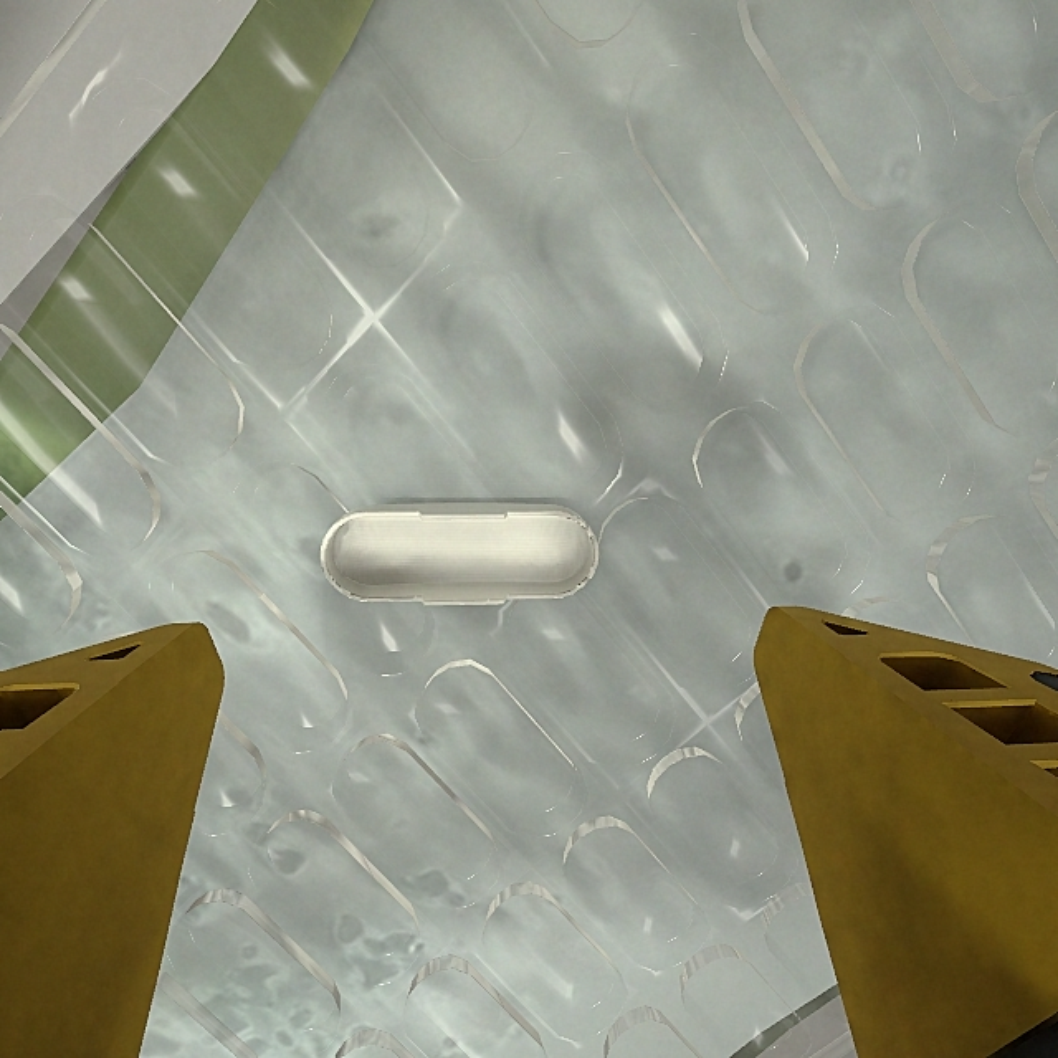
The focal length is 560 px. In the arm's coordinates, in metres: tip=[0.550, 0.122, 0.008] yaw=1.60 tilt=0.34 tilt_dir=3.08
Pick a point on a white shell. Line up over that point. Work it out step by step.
White shell: pixel (448, 548)
Where the gripper would land: (487, 538)
Gap right in the picture ≈ -0.010 m
Gap up in the picture ≈ -0.002 m
Picture right, in the arm's axes = (cos(yaw), sin(yaw)) = (cos(1.60), sin(1.60)) = (-0.029, 1.000)
Picture up, in the arm's axes = (-sin(yaw), cos(yaw)) = (-1.000, -0.029)
Move = gap right * picture right + gap up * picture up = -0.010 * (-0.029, 1.000) + (-0.002) * (-1.000, -0.029) = (0.002, -0.010) m
Goal = tip + move = (0.550, 0.122) + (0.002, -0.010) = (0.552, 0.112) m
Length of the move = sqrt(0.002^2 + (-0.010)^2) = 0.010 m
Lined up to begin with (within 0.02 m)? 0.010 < 0.02, so yes
